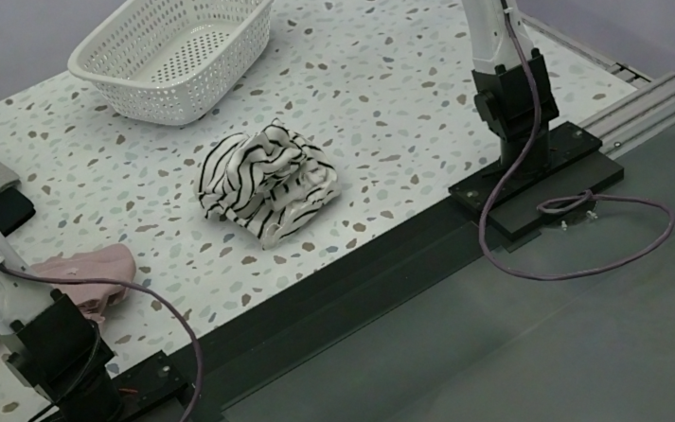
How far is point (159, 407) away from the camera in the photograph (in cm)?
111.9

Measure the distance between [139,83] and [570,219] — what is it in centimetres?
63.5

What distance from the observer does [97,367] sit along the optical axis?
106.6 centimetres

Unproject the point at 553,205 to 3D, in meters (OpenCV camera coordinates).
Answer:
(0.265, -0.006, 1.248)

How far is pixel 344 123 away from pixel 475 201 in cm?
29.6

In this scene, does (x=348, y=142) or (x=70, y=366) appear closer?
(x=70, y=366)

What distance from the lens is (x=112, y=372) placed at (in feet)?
3.92

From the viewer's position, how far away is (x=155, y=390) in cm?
112.1

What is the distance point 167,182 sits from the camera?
1.45 meters

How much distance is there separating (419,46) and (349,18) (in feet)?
0.52

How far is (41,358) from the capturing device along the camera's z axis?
1019mm

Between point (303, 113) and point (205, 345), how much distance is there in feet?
1.50

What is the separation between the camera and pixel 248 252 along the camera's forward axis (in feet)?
4.31

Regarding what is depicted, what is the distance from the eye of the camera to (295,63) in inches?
63.96

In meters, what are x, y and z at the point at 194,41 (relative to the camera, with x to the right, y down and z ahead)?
(-0.240, -0.286, 1.724)

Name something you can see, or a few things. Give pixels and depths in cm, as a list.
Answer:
- white plastic laundry basket [208,81]: 151.6 cm

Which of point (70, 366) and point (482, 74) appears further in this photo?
point (482, 74)

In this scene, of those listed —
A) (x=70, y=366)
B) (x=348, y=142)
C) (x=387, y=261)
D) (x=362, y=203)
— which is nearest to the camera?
(x=70, y=366)
